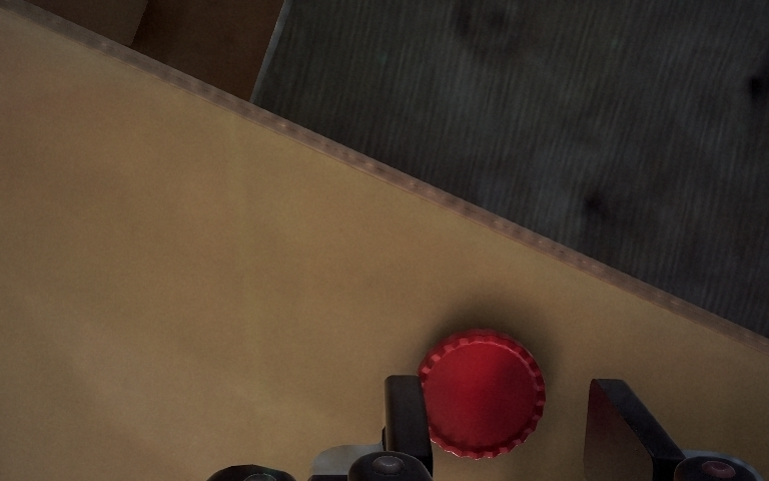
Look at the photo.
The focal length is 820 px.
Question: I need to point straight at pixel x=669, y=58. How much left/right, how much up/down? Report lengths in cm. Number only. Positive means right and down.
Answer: +13.6, -7.2

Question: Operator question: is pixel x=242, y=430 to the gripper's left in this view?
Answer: Yep

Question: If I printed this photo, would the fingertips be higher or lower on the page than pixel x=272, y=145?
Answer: Lower

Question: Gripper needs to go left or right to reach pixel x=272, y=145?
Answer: left

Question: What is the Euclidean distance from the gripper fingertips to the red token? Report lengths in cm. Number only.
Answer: 3.4

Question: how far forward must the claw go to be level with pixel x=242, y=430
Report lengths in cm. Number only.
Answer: 3.8

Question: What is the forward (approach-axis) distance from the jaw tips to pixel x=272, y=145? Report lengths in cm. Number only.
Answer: 3.9

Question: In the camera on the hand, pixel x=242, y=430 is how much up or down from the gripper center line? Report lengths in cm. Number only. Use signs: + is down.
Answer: +2.0

